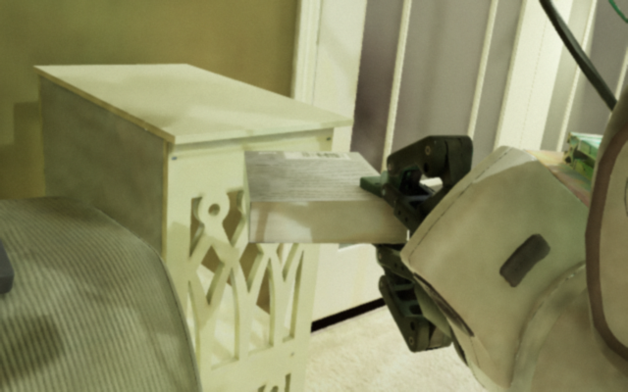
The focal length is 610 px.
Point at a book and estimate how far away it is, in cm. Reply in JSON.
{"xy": [308, 191], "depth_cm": 42.0}
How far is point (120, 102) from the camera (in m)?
0.736
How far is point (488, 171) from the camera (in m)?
0.234
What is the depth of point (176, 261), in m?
0.687
